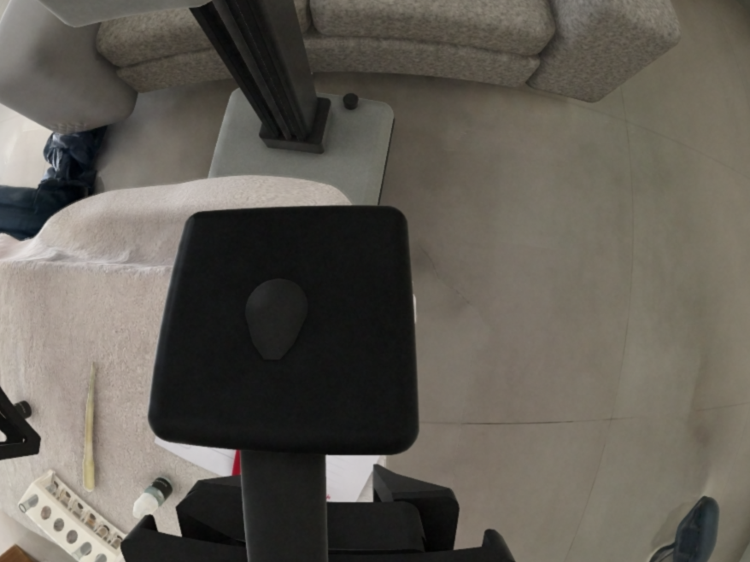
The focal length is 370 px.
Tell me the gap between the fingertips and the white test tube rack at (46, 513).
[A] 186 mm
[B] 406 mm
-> [B] 406 mm
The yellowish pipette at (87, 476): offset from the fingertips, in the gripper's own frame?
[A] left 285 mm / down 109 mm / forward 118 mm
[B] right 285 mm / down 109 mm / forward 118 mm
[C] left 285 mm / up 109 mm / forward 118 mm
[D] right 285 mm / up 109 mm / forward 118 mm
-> [A] left 285 mm / down 109 mm / forward 118 mm
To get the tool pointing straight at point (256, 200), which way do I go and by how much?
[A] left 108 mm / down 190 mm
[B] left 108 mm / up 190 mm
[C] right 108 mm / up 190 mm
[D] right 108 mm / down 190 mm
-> [B] left 108 mm / up 190 mm
